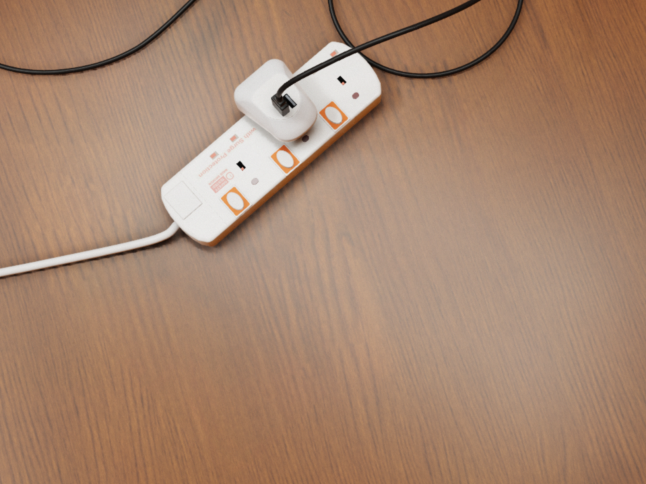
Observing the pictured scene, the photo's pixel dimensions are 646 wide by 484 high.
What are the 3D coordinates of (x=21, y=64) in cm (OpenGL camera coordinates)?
(-25.8, 15.2, -88.0)

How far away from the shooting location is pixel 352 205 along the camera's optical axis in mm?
851

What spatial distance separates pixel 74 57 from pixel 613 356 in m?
0.514

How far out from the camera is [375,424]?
0.821m

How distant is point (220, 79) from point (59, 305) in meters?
0.232

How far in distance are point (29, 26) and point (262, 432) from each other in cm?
40.0

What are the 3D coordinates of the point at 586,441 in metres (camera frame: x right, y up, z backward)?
(0.209, -0.158, -0.814)

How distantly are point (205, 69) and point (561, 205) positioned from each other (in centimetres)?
31.9

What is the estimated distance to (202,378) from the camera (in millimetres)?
831

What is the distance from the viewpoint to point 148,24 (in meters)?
0.883

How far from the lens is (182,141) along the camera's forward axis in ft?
2.837

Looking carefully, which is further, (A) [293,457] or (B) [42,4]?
(B) [42,4]

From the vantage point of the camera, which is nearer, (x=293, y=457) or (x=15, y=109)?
(x=293, y=457)

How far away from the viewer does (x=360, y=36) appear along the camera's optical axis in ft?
2.874

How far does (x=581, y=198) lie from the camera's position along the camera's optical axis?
0.847m

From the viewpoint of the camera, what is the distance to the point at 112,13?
88.6 centimetres

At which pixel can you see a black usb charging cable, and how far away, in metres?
(339, 30), 0.872 metres
